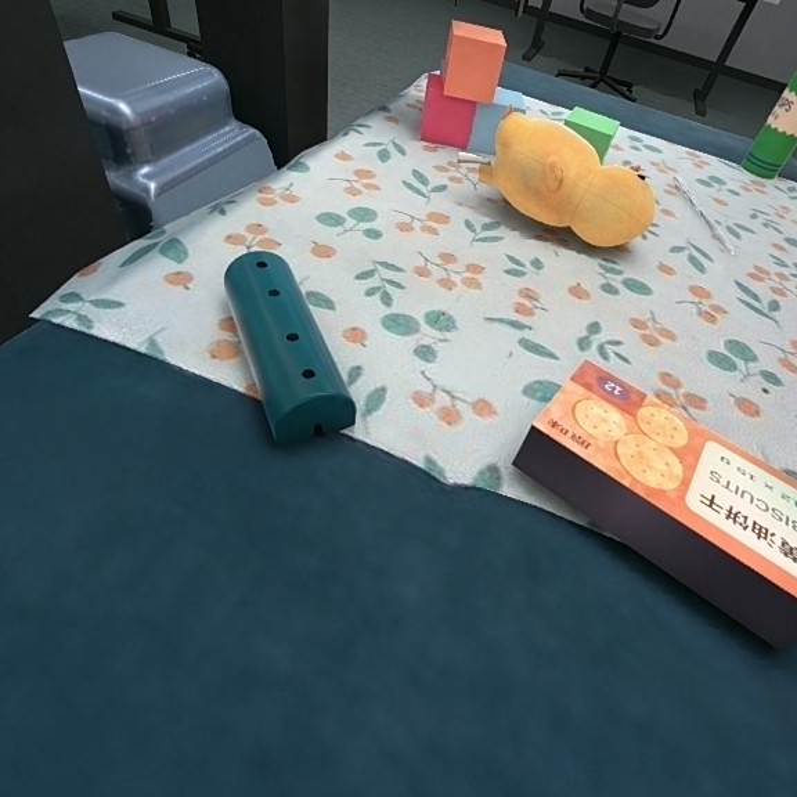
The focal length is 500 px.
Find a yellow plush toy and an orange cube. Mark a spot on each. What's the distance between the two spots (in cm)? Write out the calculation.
Yellow plush toy: pixel (570, 180), depth: about 55.9 cm
Orange cube: pixel (472, 67), depth: about 65.4 cm
Offset in the image plane: about 21.9 cm
Depth offset = 65.4 - 55.9 = 9.5 cm
Straight-line distance = sqrt(offset in the image plane^2 + depth offset^2) = sqrt(21.9^2 + 9.5^2) = 23.9 cm
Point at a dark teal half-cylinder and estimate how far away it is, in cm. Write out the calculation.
Location: (281, 320)
Edge pixels: (246, 357), (320, 332)
Apparent size = sqrt((320 - 246)^2 + (357 - 332)^2) = 78 px
True size: about 5.8 cm
Depth = focal length * true size / apparent size = 500 * 5.8 / 78 = 37.2 cm
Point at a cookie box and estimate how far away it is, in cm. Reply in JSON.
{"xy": [745, 565], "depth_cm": 29.5}
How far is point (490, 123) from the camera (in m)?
0.713
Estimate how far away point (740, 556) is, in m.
0.296
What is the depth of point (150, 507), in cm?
30.3
